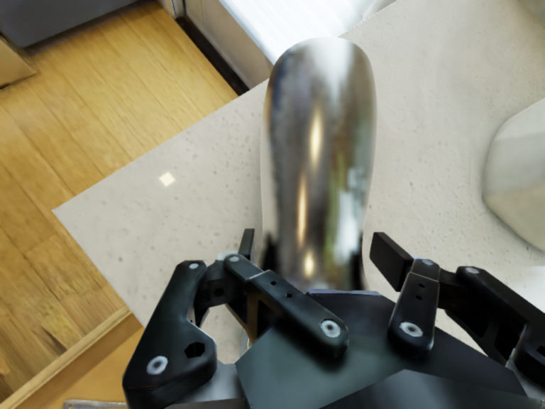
Along the camera's viewing axis, the cocktail shaker at (333,123) is 130 mm out.
The point at (119,404) appears at a camera distance of 393 mm.
From the viewpoint of this photo, the point at (469,356) is 71 mm away.
Along the camera's viewing axis, the point at (417,174) is 237 mm out.
From where the picture was taken, the point at (148,218) is about 178 mm away.
The point at (13,326) lies at roughly 858 mm from the camera.
